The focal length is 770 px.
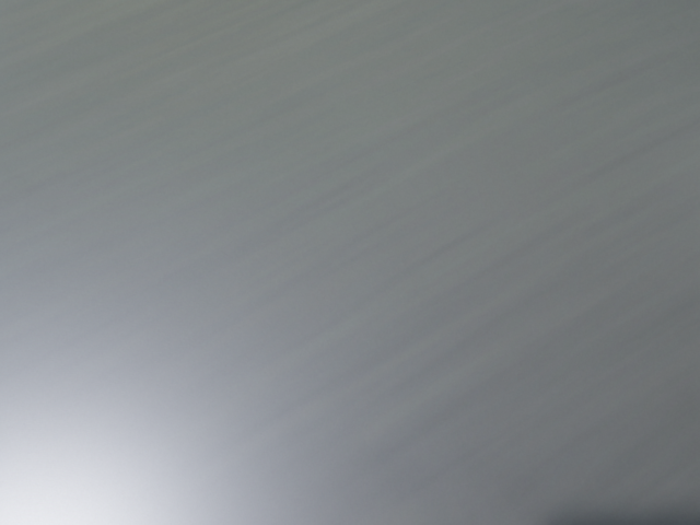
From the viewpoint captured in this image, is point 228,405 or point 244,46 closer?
point 228,405

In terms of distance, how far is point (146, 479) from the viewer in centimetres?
11.3

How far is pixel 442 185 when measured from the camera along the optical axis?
0.14 metres

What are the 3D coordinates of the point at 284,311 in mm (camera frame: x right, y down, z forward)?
(-11, 8, 125)

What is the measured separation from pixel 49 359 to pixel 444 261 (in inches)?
2.58

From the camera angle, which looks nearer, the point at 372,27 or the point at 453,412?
the point at 453,412

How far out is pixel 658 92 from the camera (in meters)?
0.15

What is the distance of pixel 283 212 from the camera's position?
5.23 inches

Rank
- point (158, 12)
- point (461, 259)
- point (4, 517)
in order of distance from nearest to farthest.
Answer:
point (4, 517), point (461, 259), point (158, 12)

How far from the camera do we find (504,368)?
0.12 m

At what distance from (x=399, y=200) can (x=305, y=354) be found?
0.03 meters

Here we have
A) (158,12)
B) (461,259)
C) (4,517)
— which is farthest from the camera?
(158,12)

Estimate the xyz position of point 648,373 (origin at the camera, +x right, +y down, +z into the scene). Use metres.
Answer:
(0.048, 0.018, 0.122)

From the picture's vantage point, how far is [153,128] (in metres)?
0.14

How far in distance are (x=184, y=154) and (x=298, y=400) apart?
0.05m

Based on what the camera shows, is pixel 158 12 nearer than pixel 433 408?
No

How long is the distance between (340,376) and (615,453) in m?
0.04

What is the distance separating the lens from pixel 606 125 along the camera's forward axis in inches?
5.63

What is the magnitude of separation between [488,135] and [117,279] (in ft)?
0.23

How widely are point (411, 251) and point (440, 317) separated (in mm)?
13

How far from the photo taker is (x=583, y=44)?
0.15 metres

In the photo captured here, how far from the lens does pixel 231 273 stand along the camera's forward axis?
0.418 feet

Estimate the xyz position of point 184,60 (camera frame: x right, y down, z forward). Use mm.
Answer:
(-32, -38, 146)
